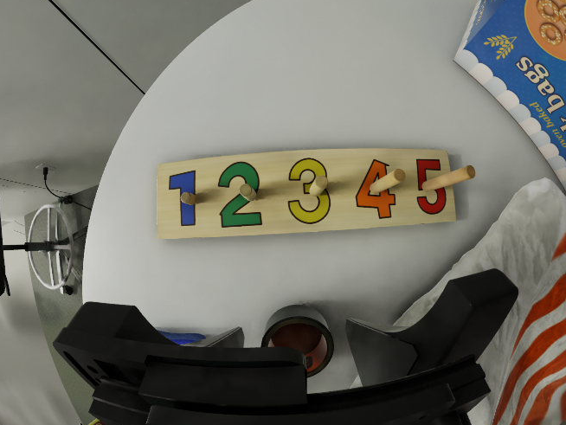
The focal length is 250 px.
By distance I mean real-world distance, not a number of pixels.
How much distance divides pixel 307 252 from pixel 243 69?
0.505ft

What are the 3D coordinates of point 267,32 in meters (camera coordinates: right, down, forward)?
(-0.012, -0.163, 0.187)

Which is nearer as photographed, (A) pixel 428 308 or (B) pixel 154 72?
(A) pixel 428 308

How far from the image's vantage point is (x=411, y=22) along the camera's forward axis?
187 mm

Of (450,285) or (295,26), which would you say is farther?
(295,26)

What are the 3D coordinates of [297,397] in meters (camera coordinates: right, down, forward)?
(0.002, 0.028, 0.031)

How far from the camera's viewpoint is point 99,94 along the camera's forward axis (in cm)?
56.5

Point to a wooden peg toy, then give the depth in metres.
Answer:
(214, 192), 0.162 metres

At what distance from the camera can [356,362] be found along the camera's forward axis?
124mm

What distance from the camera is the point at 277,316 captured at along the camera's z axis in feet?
0.50

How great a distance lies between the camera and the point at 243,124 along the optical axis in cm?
17.9

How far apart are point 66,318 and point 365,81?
2098 mm

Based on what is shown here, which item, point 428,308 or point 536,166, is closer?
point 428,308

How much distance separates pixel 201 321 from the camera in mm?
168

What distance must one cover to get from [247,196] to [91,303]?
0.10 metres

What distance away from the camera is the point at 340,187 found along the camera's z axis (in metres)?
0.16

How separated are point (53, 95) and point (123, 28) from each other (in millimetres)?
332

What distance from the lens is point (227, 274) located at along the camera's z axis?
0.17m
